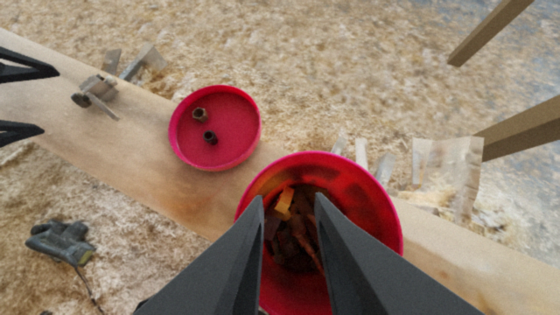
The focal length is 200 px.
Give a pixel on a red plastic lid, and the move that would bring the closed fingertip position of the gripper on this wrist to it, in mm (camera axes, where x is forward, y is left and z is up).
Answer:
(227, 110), offset (163, 78, 91)

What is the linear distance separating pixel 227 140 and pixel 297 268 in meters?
0.17

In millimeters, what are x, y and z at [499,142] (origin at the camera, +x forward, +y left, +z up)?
(563, -631, 44)

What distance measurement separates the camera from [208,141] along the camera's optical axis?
241 millimetres

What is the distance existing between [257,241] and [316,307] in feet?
0.30

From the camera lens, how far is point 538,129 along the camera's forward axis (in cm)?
47.8

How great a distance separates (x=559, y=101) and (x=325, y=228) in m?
0.73

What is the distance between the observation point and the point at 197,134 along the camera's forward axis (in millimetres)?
264

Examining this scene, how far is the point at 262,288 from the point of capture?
0.453 feet

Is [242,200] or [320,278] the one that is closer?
[242,200]

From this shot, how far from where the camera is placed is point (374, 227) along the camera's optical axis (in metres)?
0.16

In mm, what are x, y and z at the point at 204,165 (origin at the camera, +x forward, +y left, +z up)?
(250, 97, -11)

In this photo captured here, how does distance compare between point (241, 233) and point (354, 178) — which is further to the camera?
point (354, 178)

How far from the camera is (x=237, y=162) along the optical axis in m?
0.24

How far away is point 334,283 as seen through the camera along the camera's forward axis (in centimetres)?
8.4

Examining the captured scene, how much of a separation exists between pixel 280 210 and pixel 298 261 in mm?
71

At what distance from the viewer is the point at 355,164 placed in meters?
0.14

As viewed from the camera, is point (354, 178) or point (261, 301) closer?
point (261, 301)
